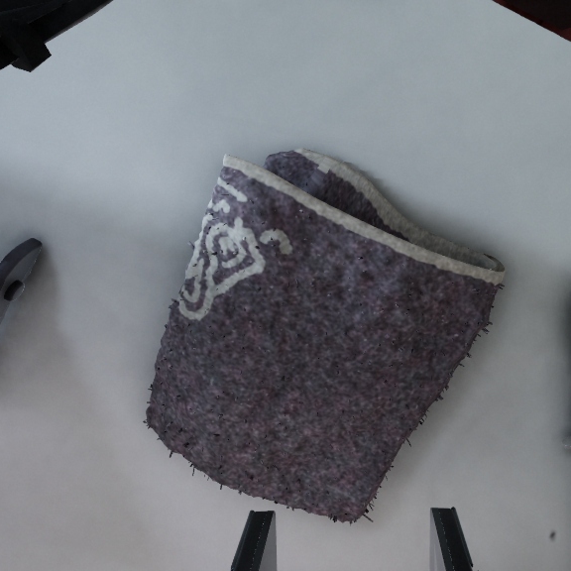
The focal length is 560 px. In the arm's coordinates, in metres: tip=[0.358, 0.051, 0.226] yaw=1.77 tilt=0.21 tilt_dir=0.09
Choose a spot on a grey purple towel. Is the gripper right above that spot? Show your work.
Grey purple towel: pixel (242, 385)
Spot straight below the gripper: (361, 329)
Gap right in the picture ≈ -0.064 m
Gap up in the picture ≈ -0.033 m
Picture right, in the arm's axes = (cos(yaw), sin(yaw)) = (cos(1.77), sin(1.77)) = (-0.198, 0.980)
Picture up, in the arm's axes = (-sin(yaw), cos(yaw)) = (-0.980, -0.198)
Move = gap right × picture right + gap up × picture up = -0.064 × (-0.198, 0.980) + (-0.033) × (-0.980, -0.198) = (0.045, -0.056) m
New position = tip + move = (0.358, 0.051) + (0.045, -0.056) = (0.403, -0.005) m
Length of the move = √(0.045² + (-0.056)²) = 0.072 m
Lined up (within 0.02 m)? 0.072 ≥ 0.02, so no
